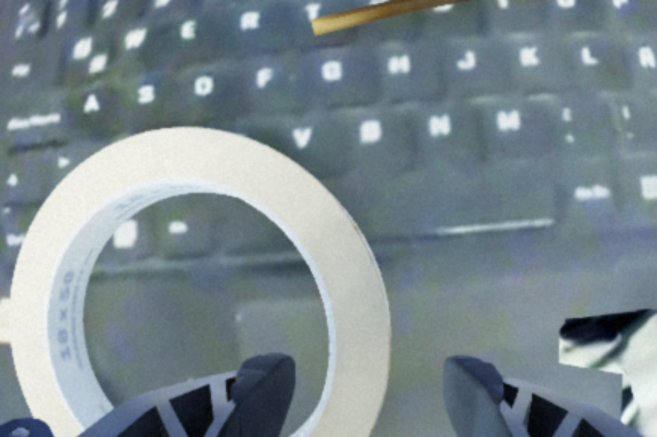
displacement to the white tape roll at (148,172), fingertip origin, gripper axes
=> 55 millimeters to the left, 45 millimeters up and 22 millimeters forward
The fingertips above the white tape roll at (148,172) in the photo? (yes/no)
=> No
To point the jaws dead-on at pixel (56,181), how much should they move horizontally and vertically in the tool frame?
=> 97 millimeters to the left and 40 millimeters up
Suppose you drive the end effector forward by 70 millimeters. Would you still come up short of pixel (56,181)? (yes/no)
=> No
